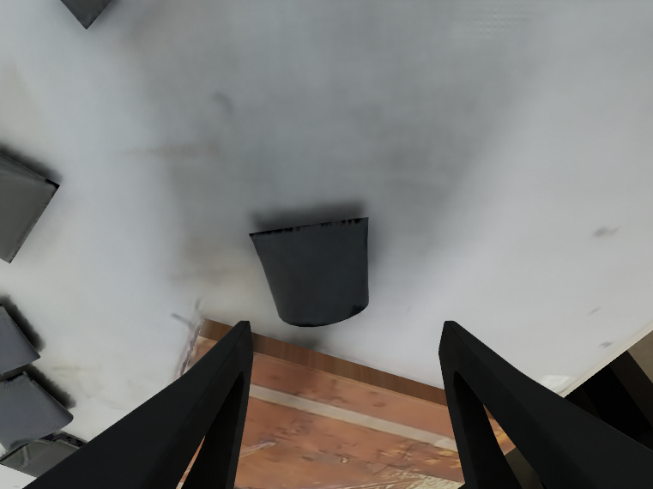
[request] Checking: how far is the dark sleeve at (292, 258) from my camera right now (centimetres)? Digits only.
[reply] 13.7
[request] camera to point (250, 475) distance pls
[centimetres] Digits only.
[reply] 23.2
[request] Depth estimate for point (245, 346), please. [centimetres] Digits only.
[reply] 11.4
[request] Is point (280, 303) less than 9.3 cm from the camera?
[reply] no
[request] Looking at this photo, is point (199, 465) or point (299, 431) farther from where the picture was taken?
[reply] point (299, 431)
